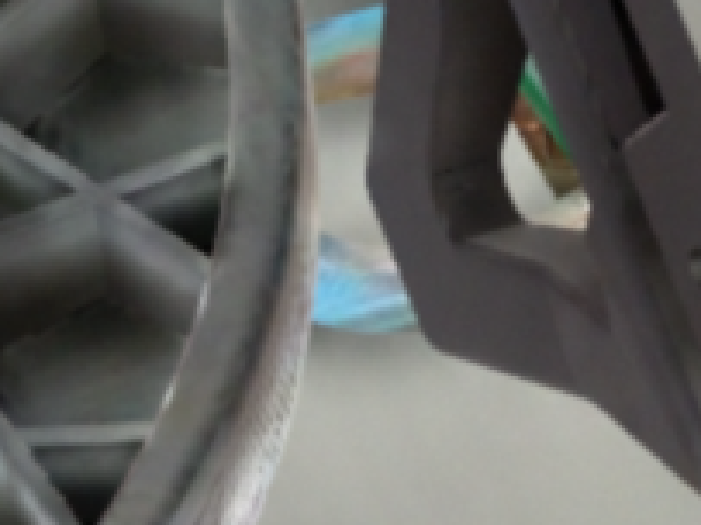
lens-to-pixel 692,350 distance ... 487 mm
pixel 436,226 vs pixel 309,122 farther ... pixel 309,122
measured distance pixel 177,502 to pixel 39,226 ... 28 mm
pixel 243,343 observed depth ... 627 mm
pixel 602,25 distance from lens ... 485 mm
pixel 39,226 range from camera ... 634 mm
